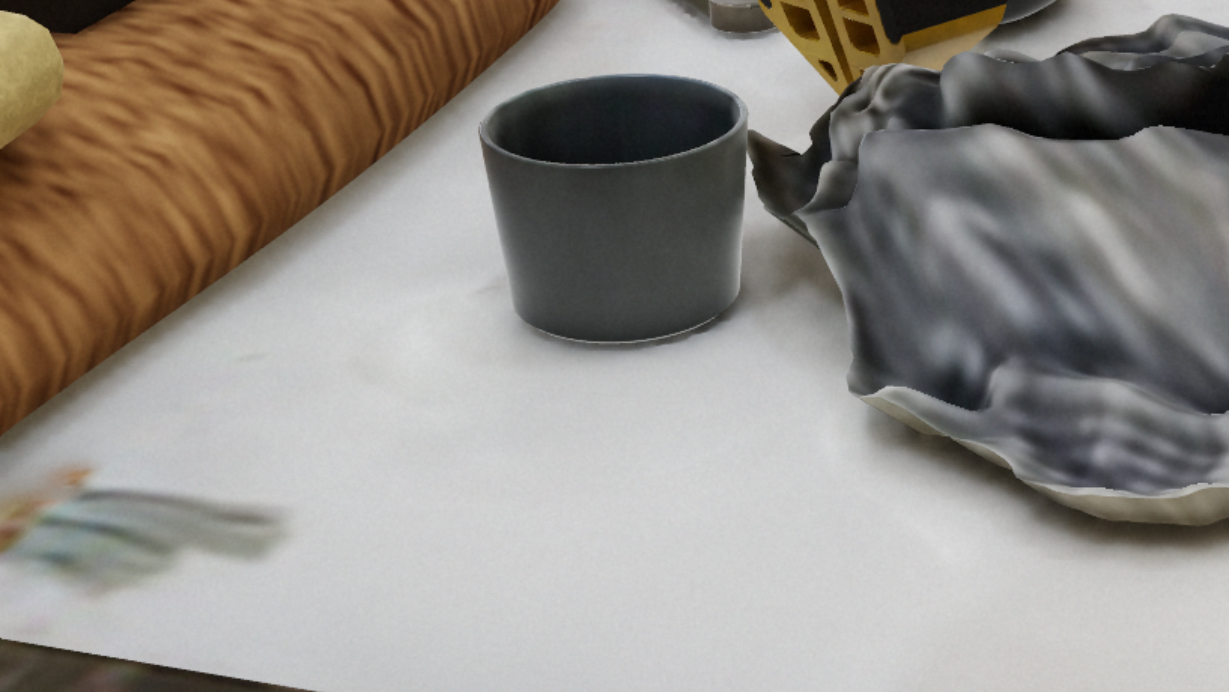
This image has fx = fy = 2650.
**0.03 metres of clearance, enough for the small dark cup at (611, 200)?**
No.

